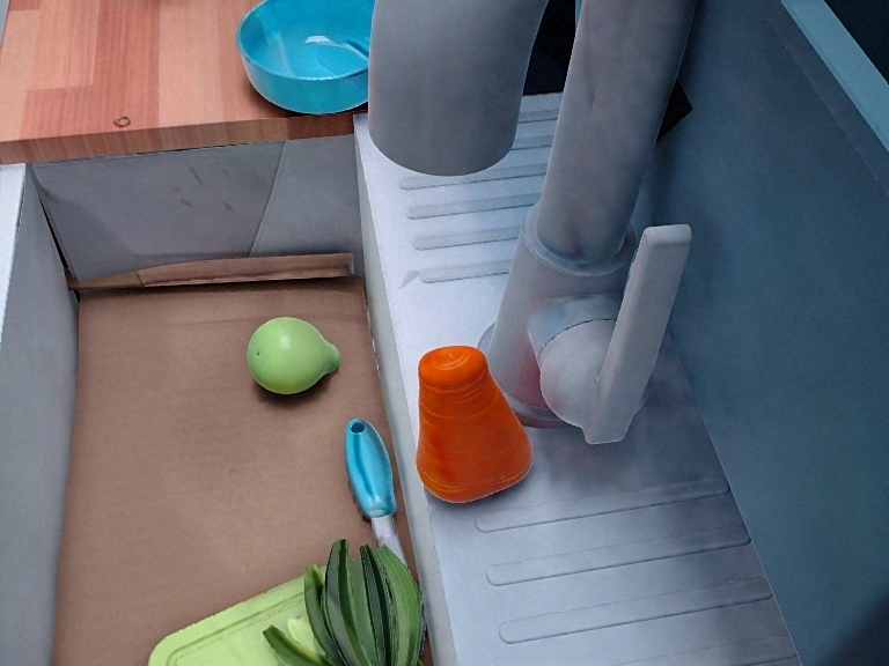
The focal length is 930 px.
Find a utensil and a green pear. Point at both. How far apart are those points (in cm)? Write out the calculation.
Utensil: pixel (376, 501), depth ≈ 39.7 cm
Green pear: pixel (281, 350), depth ≈ 43.0 cm
Offset in the image plane ≈ 7.9 cm
Depth offset = 43.0 − 39.7 = 3.3 cm
Straight-line distance = √(offset in the image plane² + depth offset²) = √(7.9² + 3.3²) = 8.6 cm
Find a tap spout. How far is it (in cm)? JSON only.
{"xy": [644, 47], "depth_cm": 21.2}
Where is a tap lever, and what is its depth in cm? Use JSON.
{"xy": [594, 359], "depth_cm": 26.2}
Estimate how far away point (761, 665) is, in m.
0.269
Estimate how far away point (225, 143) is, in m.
0.428
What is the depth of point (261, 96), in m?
0.431
